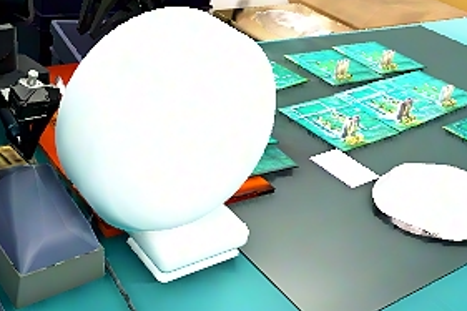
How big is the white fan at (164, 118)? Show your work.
Real size ~ 23.0 cm
Edge pixels: (134, 252), (190, 8)
Size in pixels = sqrt((190 - 134)**2 + (252 - 8)**2) = 250 px
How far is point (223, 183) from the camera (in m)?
0.553
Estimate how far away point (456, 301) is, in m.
0.569
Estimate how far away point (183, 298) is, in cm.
52.2
